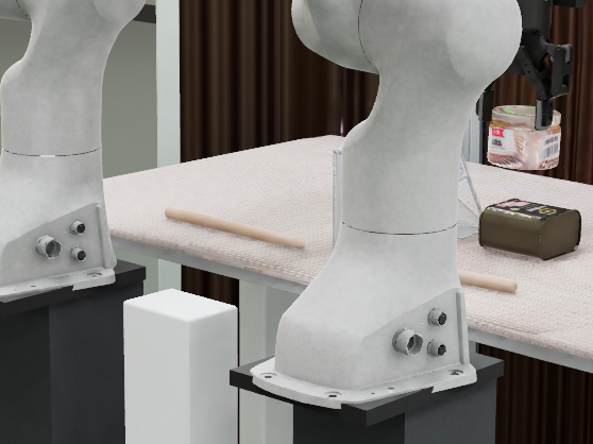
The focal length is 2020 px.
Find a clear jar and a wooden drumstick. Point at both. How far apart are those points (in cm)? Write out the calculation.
Clear jar: at (511, 154), depth ~ 241.2 cm
Wooden drumstick: at (243, 231), depth ~ 244.2 cm
Offset in the image plane ~ 33.4 cm
Depth offset = 244.2 - 241.2 = 3.0 cm
Total distance = sqrt(offset in the image plane**2 + depth offset**2) = sqrt(33.4**2 + 3.0**2) = 33.5 cm
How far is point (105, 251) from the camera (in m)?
2.23
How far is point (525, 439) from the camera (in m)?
3.05
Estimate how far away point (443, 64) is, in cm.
177.6
